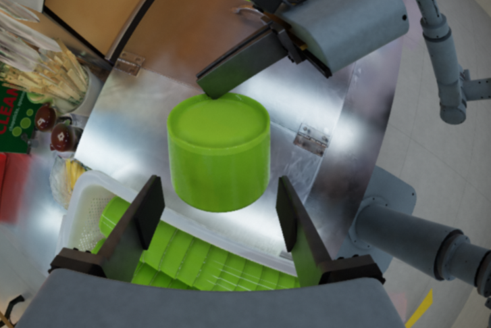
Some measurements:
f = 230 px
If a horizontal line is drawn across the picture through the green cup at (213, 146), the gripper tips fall below it.
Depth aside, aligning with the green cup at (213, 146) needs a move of 0.005 metres to the left and 0.031 metres up.
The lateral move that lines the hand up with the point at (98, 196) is 0.239 metres to the left.
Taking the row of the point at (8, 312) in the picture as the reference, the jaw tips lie above it.
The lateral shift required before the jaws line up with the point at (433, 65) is 0.354 metres to the right.
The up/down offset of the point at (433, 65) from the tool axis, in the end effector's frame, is 0.131 metres up.
